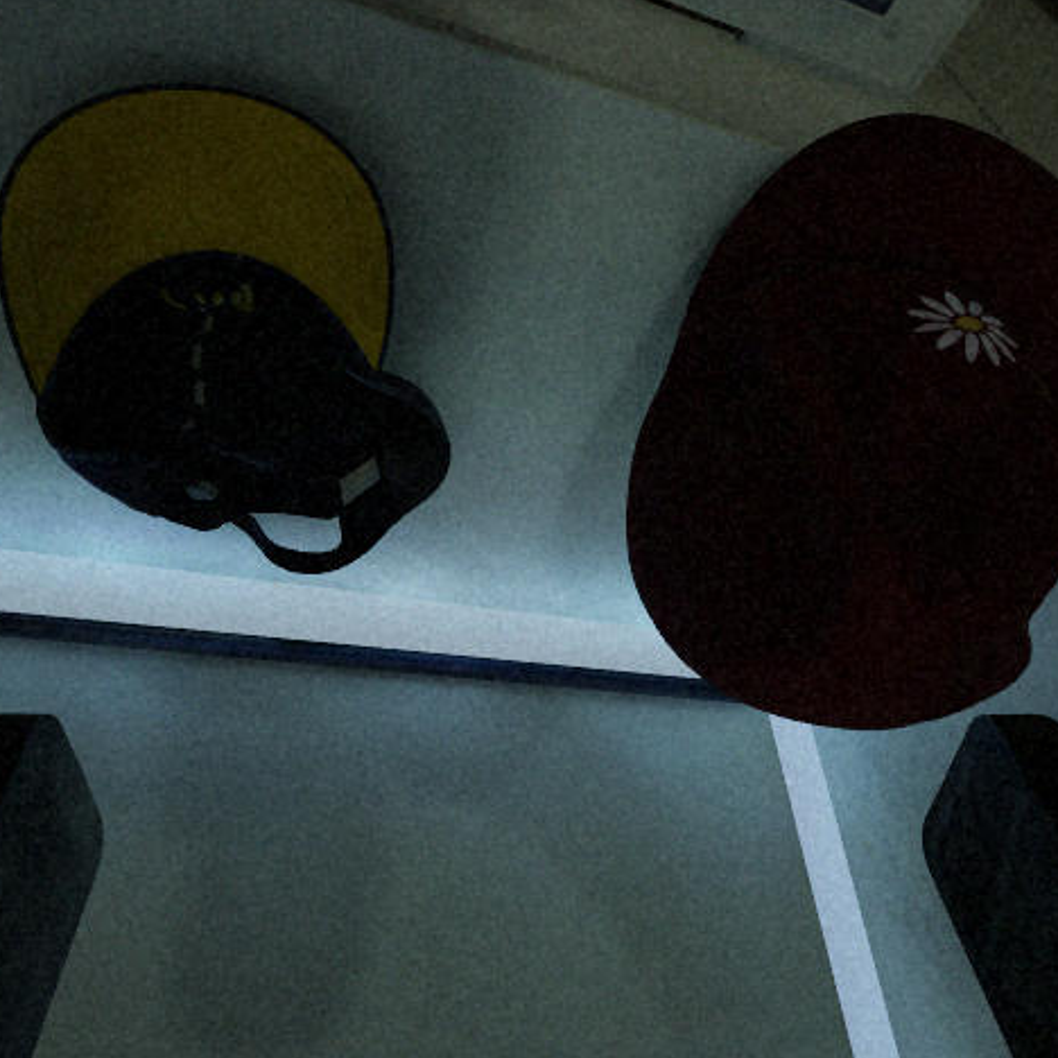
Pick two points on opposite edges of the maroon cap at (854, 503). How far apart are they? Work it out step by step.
Physical span ~ 27.0 cm
Opposite edges: (774, 714), (994, 136)
Span in the image = sqrt((994 - 774)**2 + (714 - 136)**2) = 618 px
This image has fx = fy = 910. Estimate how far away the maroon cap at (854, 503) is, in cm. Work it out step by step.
Distance = focal length * physical span / span in the image = 910 * 27.0 / 618 = 39.8 cm
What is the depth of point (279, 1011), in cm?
49.1
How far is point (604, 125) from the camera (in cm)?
39.8
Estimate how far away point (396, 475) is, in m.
0.513
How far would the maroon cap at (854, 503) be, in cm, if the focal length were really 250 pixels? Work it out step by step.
Distance = focal length * physical span / span in the image = 250 * 27.0 / 618 = 10.9 cm
